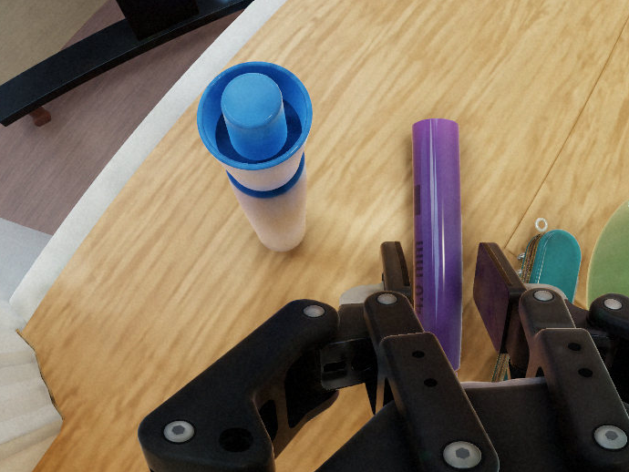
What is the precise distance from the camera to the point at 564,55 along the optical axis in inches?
7.94

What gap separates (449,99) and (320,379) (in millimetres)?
131

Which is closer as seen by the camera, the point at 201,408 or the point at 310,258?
the point at 201,408

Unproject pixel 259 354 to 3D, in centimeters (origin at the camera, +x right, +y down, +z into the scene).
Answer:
(-1.2, 2.5, 10.3)

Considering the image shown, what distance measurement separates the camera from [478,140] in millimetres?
194

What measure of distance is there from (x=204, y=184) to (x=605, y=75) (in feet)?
0.624

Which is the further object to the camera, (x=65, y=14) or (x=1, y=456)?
(x=65, y=14)

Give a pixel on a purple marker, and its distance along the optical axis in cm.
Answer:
(437,304), 16.7 cm

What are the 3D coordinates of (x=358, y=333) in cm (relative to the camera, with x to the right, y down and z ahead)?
(1.0, 2.4, 12.0)

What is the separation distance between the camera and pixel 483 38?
0.201 meters

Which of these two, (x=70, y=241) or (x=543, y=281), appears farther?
(x=70, y=241)

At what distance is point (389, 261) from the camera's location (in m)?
0.148

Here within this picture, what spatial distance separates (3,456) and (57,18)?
113.1cm

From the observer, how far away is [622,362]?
11.9cm

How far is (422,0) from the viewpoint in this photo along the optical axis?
0.203 meters

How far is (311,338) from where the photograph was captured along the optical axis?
111mm

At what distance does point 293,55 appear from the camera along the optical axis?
0.197 m

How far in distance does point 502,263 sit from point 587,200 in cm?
8.1
